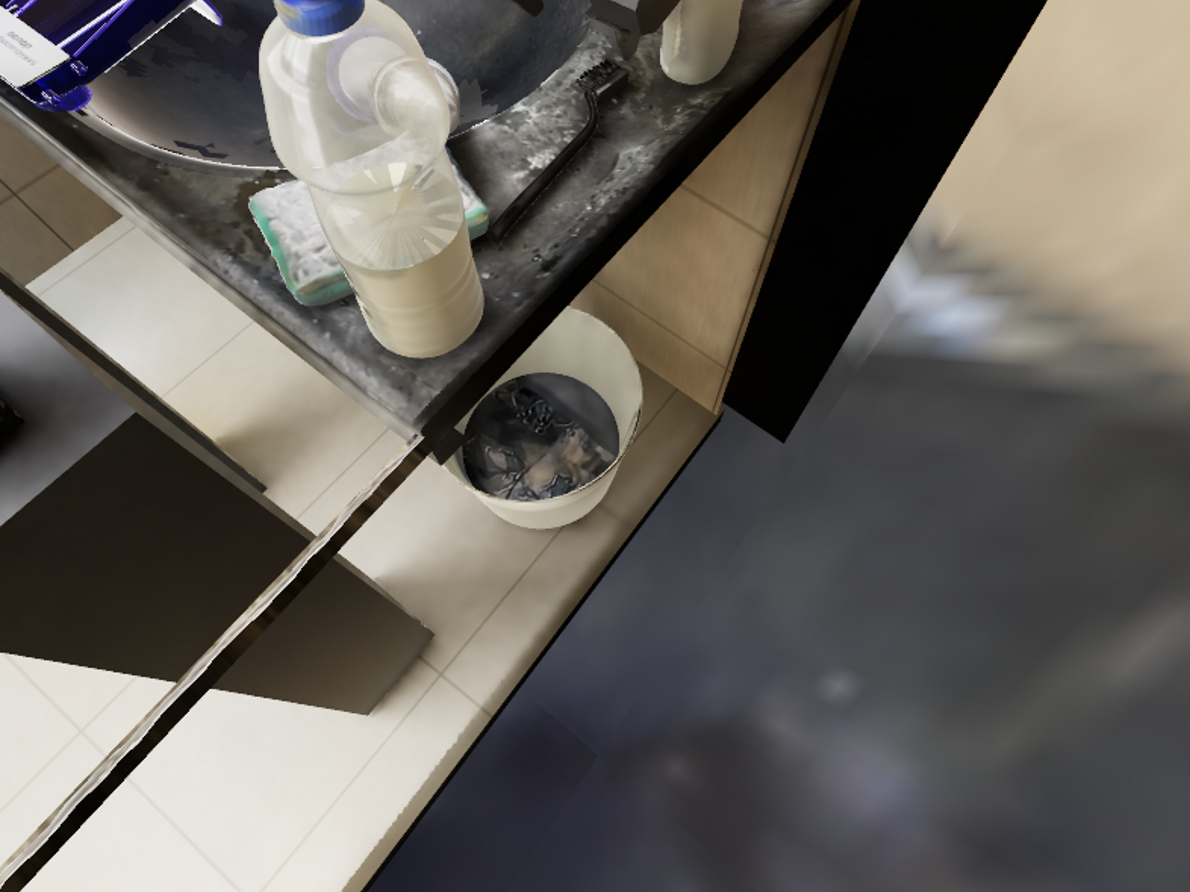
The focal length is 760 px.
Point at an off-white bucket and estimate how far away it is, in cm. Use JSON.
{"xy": [601, 367], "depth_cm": 122.0}
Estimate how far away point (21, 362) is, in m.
0.420
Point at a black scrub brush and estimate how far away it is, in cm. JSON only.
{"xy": [612, 81], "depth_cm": 52.6}
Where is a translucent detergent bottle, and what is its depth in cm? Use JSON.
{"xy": [358, 130], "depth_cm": 27.6}
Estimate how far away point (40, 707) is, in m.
1.094
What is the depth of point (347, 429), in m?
1.316
